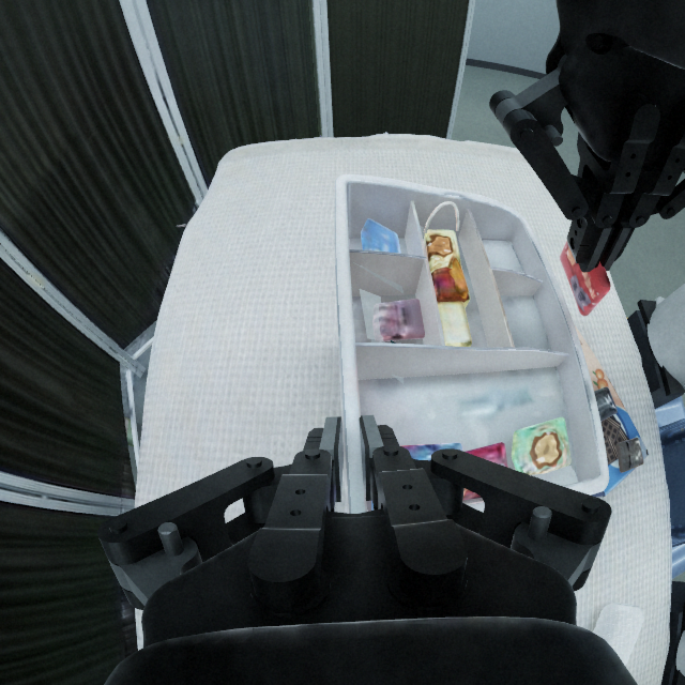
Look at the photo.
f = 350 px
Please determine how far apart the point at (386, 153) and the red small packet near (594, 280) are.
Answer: approximately 581 millimeters
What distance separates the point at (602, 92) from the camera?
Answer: approximately 72 millimeters
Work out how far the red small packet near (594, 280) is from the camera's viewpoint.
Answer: approximately 152 millimeters
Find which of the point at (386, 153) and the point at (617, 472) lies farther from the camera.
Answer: the point at (386, 153)
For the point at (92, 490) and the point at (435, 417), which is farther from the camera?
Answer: the point at (92, 490)
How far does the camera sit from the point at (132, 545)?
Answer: approximately 63 millimeters
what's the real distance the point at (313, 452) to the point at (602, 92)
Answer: approximately 154 millimeters
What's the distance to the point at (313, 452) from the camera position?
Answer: approximately 110 millimeters
